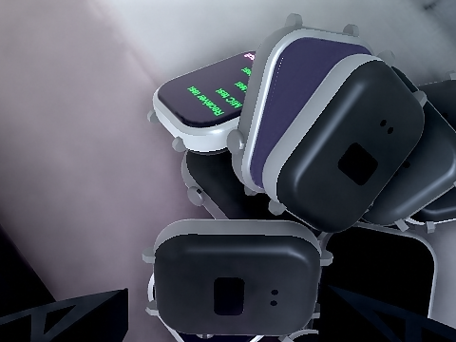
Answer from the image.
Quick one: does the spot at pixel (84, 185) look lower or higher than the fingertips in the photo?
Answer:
Higher
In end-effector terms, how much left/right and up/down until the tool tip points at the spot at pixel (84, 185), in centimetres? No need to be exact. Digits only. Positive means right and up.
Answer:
-5, +2
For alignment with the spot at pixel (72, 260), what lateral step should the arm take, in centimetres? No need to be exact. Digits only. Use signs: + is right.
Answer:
-5
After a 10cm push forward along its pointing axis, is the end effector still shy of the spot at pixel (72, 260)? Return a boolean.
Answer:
False
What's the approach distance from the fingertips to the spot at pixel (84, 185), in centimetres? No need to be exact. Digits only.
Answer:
6
